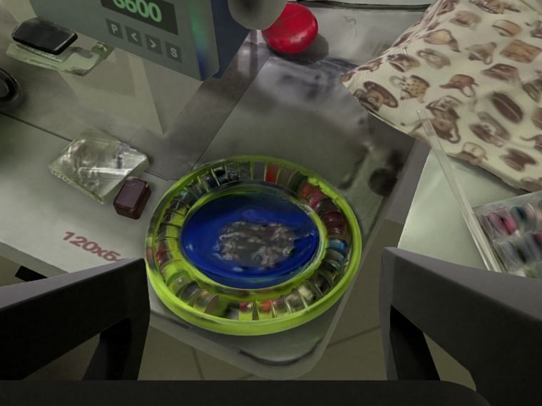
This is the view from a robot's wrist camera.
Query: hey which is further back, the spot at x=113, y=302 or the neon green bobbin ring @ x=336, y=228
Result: The neon green bobbin ring @ x=336, y=228
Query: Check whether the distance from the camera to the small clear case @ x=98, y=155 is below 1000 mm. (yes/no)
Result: Yes
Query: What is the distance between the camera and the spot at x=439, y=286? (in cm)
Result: 8.1 cm
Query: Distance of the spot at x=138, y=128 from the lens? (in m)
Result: 0.561 m
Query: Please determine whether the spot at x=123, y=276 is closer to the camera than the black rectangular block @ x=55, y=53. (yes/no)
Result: Yes
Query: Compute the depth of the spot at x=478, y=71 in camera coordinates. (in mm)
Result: 482 mm
